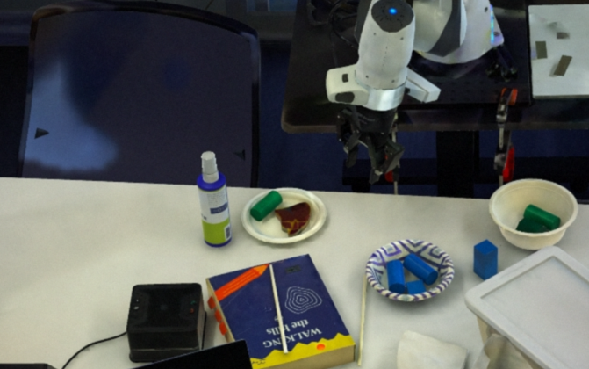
**Camera distance of the white napkin seen at 439,368?
A: 1.64 m
B: 0.96 m
C: 2.81 m**
C

**Depth of the white rectangular board seen at 571,43 from the viewer?
A: 1.44 m
B: 2.17 m
C: 3.27 m
D: 4.91 m**
C

**How far off is the white bowl seen at 524,193 from the point at 582,241?
A: 0.58 m
B: 0.14 m
C: 1.21 m
D: 0.28 m**
B

**How far would I have to move to get from the white rectangular board seen at 571,43 to the white napkin seen at 439,368 in a straight line?
A: 0.78 m
B: 1.15 m
C: 0.52 m**
A

